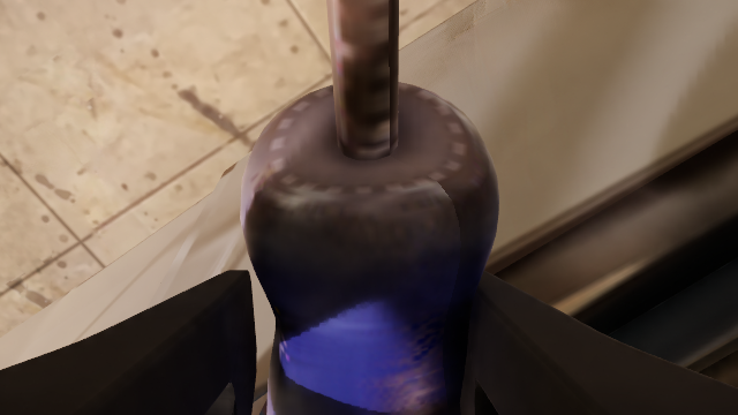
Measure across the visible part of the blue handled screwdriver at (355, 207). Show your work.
Real span ≈ 2.3 cm
Edges: (241, 207), (499, 207)
Span in the image = 499 - 241 = 258 px
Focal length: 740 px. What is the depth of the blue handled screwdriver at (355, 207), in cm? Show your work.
Distance = focal length × real span / span in the image = 740 × 2.3 / 258 = 6.6 cm
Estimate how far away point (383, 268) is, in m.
0.065
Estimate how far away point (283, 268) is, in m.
0.067
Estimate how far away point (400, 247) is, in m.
0.064
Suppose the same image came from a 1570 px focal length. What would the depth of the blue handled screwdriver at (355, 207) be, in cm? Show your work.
Distance = focal length × real span / span in the image = 1570 × 2.3 / 258 = 14.0 cm
